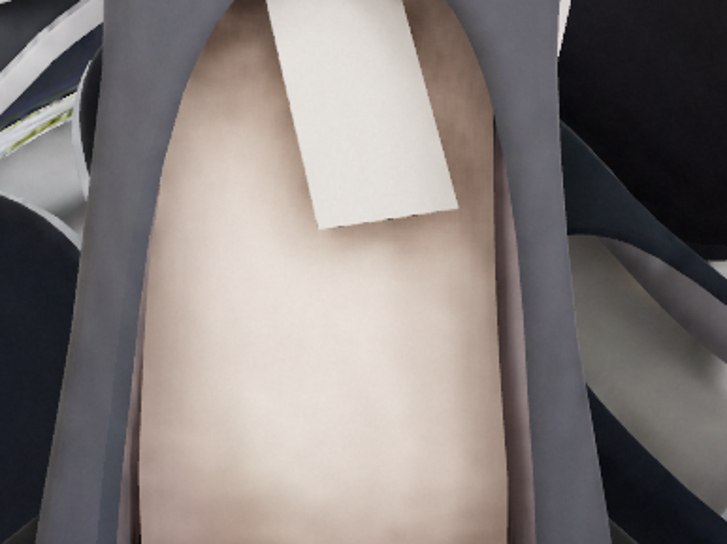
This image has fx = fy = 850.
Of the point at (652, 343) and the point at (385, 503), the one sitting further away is the point at (652, 343).
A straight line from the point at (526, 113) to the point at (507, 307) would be 0.028 meters long.
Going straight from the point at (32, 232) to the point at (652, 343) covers 0.184 meters.
